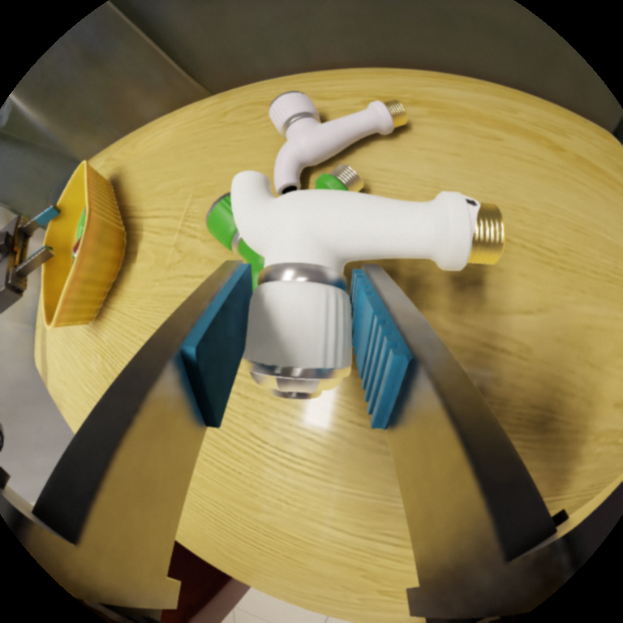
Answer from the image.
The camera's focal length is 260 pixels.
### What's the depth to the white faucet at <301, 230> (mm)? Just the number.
74

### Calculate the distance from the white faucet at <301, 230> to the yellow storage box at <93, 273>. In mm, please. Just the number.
245

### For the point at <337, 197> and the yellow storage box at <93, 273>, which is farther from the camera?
yellow storage box at <93, 273>

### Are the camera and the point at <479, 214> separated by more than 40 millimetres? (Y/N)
Y

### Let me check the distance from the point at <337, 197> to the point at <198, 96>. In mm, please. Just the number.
334

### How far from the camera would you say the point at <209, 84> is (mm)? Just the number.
207

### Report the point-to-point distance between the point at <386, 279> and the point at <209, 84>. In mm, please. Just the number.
335

